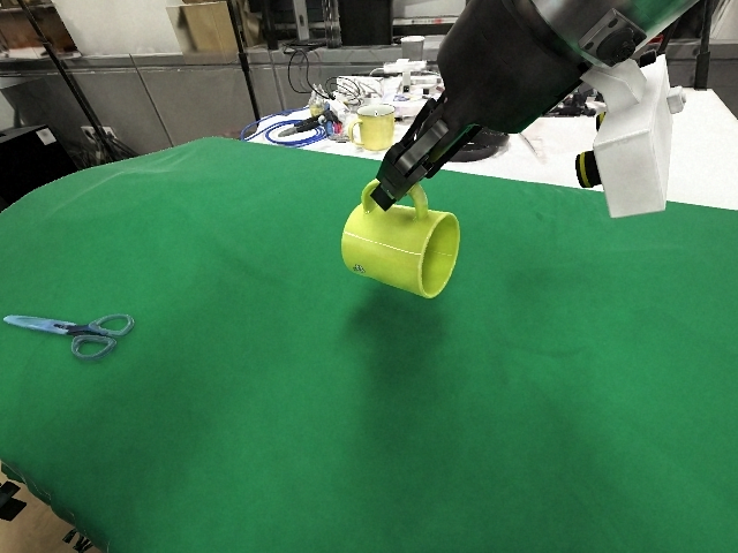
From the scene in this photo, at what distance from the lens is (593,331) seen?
0.364m

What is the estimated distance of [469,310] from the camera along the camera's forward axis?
396mm

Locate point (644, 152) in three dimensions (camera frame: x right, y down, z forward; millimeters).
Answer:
(116, -52, 139)

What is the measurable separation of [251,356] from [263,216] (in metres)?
0.295

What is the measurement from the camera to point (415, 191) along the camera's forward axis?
0.287 metres

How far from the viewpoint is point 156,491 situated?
273 millimetres

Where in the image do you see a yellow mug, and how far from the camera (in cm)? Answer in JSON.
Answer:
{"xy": [371, 138], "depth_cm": 79.9}

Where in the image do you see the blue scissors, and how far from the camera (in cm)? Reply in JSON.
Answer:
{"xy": [84, 336], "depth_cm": 39.1}

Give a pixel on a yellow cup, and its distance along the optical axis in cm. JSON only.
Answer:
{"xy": [407, 237], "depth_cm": 29.8}

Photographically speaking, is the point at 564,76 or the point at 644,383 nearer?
the point at 564,76

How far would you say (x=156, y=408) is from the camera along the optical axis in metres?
0.326

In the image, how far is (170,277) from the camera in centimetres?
47.2

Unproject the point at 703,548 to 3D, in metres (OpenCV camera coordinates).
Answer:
(0.231, 0.188, 0.228)

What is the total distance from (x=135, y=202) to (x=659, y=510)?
2.629 ft

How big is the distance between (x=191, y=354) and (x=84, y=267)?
27.9cm

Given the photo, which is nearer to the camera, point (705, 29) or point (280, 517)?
point (280, 517)

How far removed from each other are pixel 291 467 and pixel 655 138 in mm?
325

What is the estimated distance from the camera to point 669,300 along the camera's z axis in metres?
0.390

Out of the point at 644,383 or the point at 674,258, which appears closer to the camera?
the point at 644,383

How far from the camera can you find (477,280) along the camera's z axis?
428mm
